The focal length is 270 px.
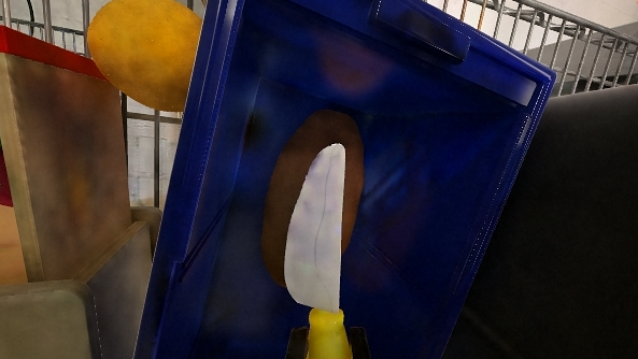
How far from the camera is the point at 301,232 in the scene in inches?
4.77

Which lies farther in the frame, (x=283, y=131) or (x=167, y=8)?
(x=283, y=131)

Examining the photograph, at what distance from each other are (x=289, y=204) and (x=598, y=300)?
15.4cm

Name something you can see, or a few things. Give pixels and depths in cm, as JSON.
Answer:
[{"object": "yellow handled white utensil", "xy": [314, 228], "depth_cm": 12.0}]

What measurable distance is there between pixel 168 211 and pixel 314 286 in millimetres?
70

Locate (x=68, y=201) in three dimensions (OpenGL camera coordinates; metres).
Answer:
(-0.120, -0.011, -0.132)

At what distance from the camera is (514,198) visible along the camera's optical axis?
0.380ft

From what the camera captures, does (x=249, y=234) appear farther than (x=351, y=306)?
Yes

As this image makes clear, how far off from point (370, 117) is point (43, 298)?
21.9cm

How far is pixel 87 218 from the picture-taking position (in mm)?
147

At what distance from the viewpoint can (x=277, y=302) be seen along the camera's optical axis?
248 millimetres

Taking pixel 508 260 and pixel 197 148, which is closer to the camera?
pixel 197 148

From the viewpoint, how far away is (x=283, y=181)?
0.189 metres

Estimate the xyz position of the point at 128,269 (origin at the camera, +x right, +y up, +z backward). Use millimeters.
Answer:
(-119, -56, -171)

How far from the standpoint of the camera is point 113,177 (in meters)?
0.175

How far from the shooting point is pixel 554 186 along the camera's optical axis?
0.100 m

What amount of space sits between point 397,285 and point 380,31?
135 mm

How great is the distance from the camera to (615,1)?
3.782 feet
